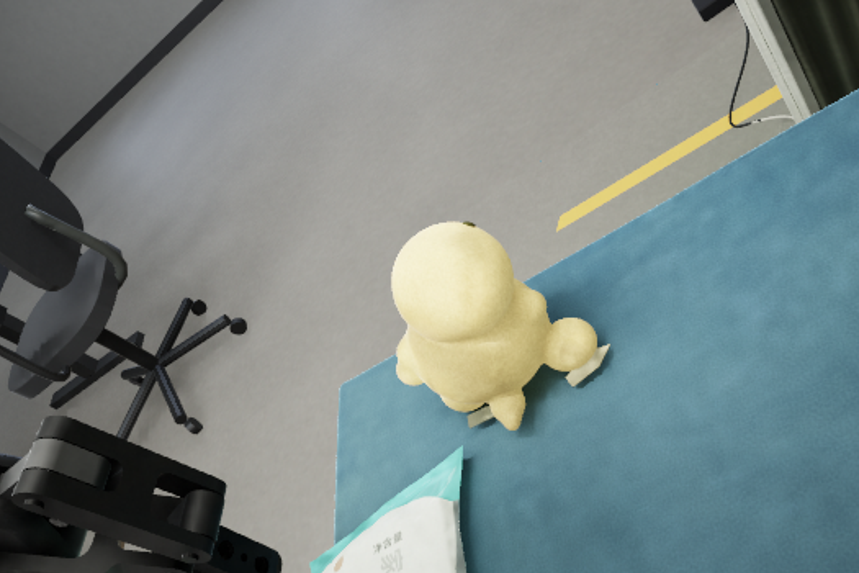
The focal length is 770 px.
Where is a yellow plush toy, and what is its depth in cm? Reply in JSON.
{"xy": [504, 336], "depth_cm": 58.3}
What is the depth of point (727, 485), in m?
0.502
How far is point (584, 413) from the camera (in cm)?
60.5
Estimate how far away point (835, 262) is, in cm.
53.4
